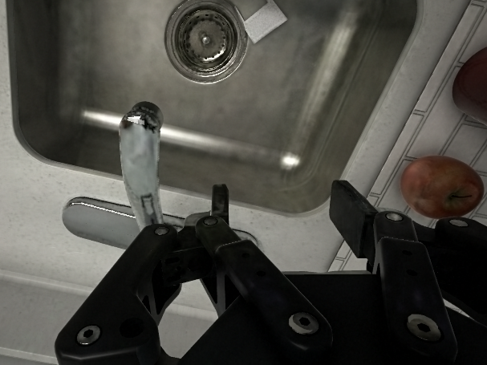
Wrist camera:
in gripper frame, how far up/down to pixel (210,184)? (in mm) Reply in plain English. In the gripper's own frame, the vertical correction needed to align with pixel (210,184) is 101 millimetres down.
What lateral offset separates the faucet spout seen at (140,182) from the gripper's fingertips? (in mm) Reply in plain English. Estimate: 82 millimetres left.
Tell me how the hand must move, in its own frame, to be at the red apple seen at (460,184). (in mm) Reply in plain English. In the end effector's own frame, reaching the red apple seen at (460,184) takes a move of 195 millimetres right, 44 millimetres down and 127 millimetres forward.
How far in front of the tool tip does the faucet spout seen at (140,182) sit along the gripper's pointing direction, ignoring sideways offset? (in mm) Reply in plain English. About 42 millimetres along the axis.
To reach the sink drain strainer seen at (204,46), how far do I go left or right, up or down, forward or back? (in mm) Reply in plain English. Should be 48 millimetres left, 76 millimetres up and 359 millimetres forward.
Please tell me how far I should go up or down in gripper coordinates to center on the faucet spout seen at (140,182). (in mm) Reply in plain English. The up/down offset of the faucet spout seen at (140,182) from the tool axis, in the tool frame, is 12 millimetres down.
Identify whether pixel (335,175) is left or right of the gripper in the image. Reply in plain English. For pixel (335,175), it's right.
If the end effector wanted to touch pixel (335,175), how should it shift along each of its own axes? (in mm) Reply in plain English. The TCP reaches pixel (335,175) after a tool-frame translation of 119 millimetres right, 73 millimetres down and 219 millimetres forward.
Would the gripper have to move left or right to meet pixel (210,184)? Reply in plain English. I'd say left.
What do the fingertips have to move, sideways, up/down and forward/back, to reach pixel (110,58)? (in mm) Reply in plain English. I'd say 185 millimetres left, 60 millimetres up and 331 millimetres forward.
